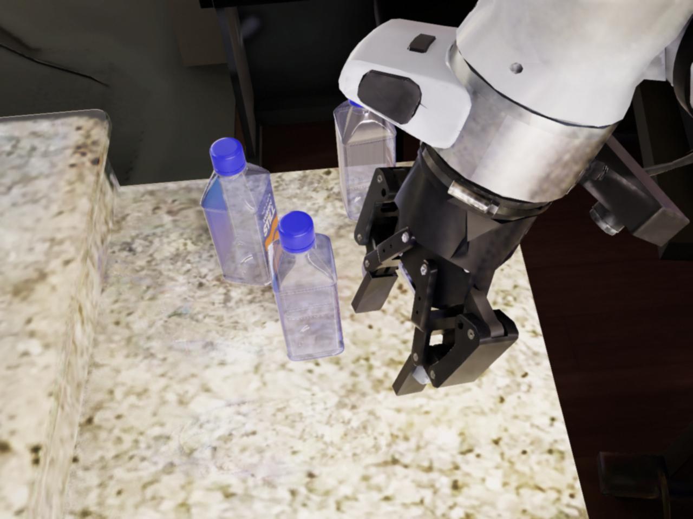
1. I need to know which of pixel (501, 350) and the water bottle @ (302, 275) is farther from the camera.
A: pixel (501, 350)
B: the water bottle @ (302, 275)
B: the water bottle @ (302, 275)
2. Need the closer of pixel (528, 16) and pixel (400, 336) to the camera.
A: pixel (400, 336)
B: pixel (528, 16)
B: pixel (528, 16)
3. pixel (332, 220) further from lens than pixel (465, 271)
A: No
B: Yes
B: Yes
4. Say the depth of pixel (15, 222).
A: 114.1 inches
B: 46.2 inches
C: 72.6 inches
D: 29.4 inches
D: 29.4 inches
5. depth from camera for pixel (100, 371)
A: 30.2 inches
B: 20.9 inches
A: 30.2 inches
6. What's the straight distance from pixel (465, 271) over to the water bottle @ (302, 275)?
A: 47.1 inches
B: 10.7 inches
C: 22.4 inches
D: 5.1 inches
B: 10.7 inches
